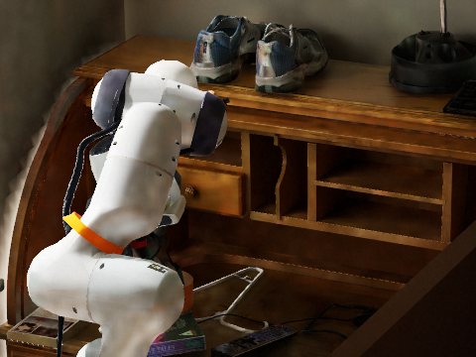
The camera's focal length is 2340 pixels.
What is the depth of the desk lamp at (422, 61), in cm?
429.5
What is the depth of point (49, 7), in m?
4.488
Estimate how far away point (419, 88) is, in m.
4.286
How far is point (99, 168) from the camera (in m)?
4.128
